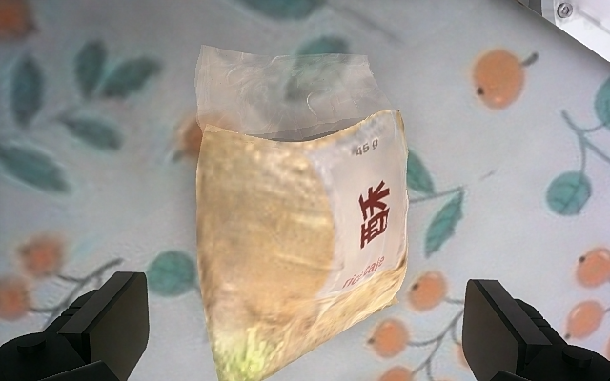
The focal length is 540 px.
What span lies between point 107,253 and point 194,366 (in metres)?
0.066

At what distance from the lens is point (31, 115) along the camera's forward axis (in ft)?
0.708

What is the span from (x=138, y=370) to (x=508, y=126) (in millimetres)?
198

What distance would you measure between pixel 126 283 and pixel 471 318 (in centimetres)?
8.7

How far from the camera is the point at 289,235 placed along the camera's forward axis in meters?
0.167

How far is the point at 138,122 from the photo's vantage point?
0.221 metres

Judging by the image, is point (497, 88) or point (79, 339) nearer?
point (79, 339)

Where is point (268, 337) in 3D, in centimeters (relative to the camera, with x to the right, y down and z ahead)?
(-1.3, 5.1, 18.9)

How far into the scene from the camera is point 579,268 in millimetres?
261

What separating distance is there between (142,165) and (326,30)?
0.307 ft

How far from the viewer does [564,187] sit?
9.80 inches

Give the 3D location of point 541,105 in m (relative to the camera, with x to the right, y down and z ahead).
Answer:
(0.103, -0.037, 0.237)

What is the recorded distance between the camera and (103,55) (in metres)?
0.214

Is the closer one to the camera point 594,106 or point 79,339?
point 79,339

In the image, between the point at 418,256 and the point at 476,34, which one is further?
the point at 418,256

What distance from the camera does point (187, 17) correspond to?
0.214m

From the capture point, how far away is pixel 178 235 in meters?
0.234

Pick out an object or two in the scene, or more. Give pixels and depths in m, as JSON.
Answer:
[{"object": "snack pouch", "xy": [288, 203], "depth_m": 0.163}]
